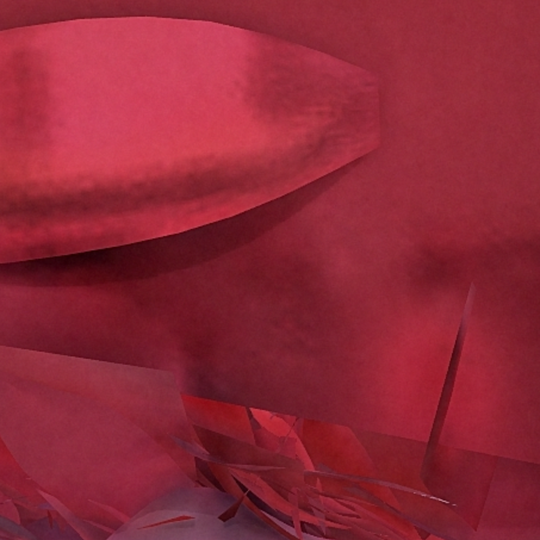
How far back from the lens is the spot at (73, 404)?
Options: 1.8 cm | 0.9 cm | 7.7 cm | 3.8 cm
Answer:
7.7 cm
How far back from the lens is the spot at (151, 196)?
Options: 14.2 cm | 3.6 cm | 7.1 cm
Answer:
7.1 cm
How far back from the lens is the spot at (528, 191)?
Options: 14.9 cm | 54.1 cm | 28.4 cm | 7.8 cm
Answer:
7.8 cm
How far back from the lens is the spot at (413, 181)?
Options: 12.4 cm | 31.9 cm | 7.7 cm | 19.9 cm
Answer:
7.7 cm
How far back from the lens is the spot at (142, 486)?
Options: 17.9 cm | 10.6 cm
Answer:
10.6 cm
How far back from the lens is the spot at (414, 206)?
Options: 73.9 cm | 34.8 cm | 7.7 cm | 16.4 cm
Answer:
7.7 cm
